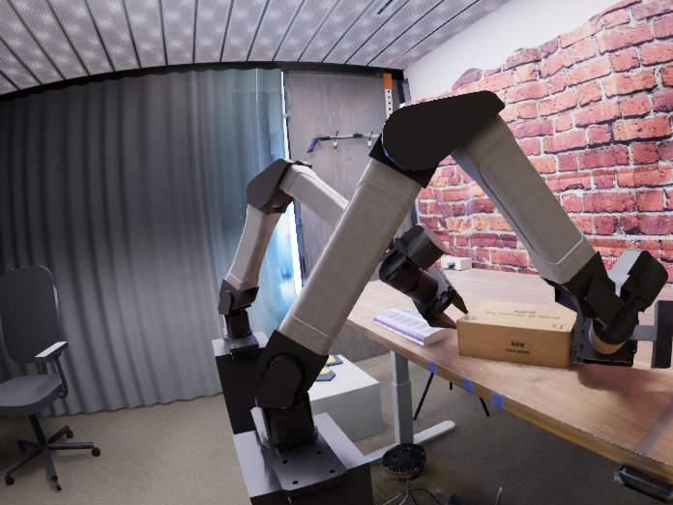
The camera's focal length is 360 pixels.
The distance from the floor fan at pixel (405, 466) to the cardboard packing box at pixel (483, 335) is 1083 mm.
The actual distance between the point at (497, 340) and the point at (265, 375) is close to 410 mm.
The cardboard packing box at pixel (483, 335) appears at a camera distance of 585 mm.
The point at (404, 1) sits 1772 mm from the camera.
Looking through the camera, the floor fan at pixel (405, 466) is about 1344 mm away.
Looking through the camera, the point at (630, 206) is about 817 mm away.
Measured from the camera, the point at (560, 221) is 322 mm away.
